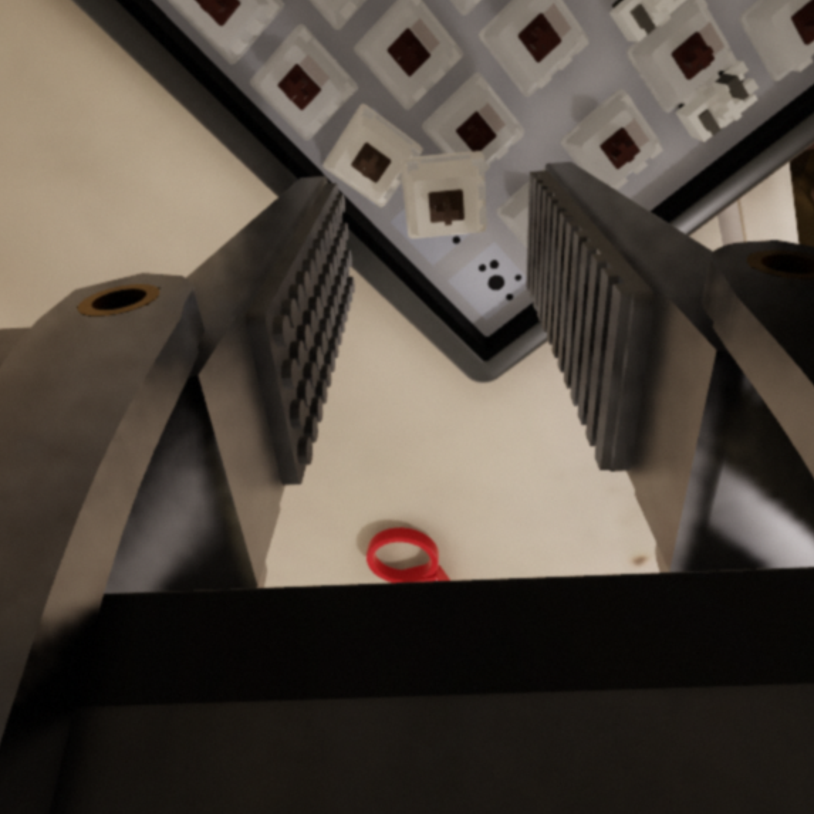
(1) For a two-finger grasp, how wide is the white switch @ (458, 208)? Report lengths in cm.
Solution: 1.5 cm
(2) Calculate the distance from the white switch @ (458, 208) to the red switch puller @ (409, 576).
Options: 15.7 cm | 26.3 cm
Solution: 15.7 cm
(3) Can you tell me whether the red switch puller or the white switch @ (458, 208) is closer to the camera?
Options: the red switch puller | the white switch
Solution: the white switch
